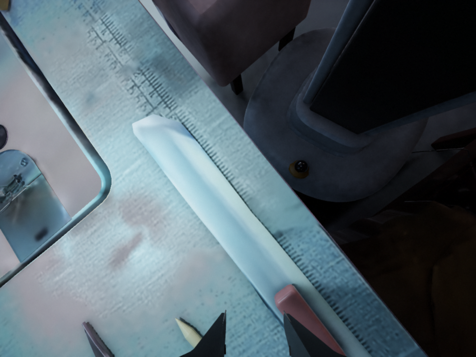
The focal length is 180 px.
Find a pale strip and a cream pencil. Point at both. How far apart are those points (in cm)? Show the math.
Pale strip: at (197, 183), depth ≈ 13.4 cm
Cream pencil: at (192, 337), depth ≈ 13.0 cm
Offset in the image plane ≈ 11.3 cm
Depth offset = 13.4 - 13.0 = 0.4 cm
Straight-line distance = √(offset in the image plane² + depth offset²) = √(11.3² + 0.4²) = 11.3 cm
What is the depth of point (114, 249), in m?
0.148
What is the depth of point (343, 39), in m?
0.245
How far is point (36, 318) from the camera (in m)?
0.154
